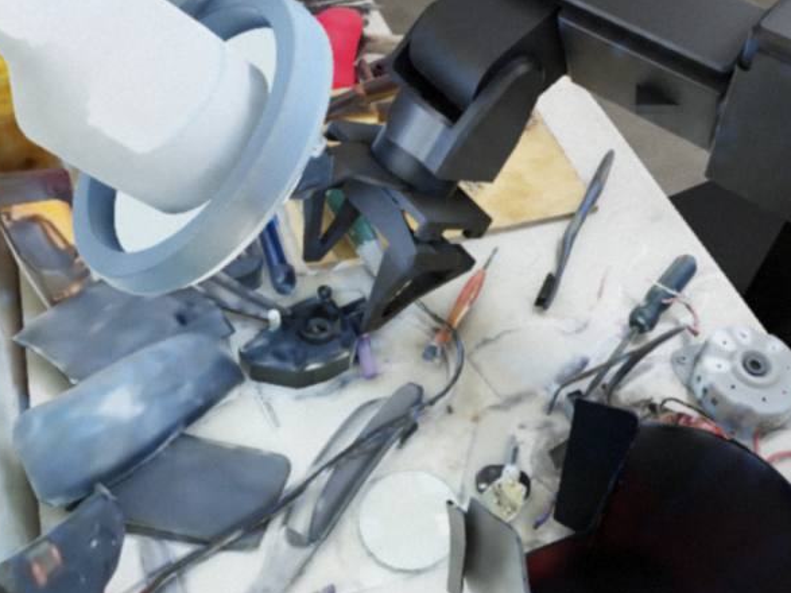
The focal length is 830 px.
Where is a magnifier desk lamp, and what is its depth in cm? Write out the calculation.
Pixel: (171, 206)
Opposite edges: (51, 153), (328, 38)
Size in the image = sqrt((328 - 51)**2 + (153 - 38)**2) = 300 px
True size ~ 10.8 cm
Depth = focal length * true size / size in the image = 830 * 10.8 / 300 = 29.9 cm
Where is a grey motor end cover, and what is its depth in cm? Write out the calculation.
Pixel: (739, 407)
Opposite edges: (718, 328), (768, 432)
Size in the image = sqrt((768 - 718)**2 + (432 - 328)**2) = 115 px
True size ~ 7.8 cm
Depth = focal length * true size / size in the image = 830 * 7.8 / 115 = 56.3 cm
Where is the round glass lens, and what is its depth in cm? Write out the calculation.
Pixel: (388, 511)
Opposite edges: (398, 568), (415, 471)
Size in the image = sqrt((415 - 398)**2 + (568 - 471)**2) = 98 px
True size ~ 5.8 cm
Depth = focal length * true size / size in the image = 830 * 5.8 / 98 = 49.1 cm
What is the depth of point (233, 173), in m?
0.296
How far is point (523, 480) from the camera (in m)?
0.517
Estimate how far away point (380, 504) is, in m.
0.496
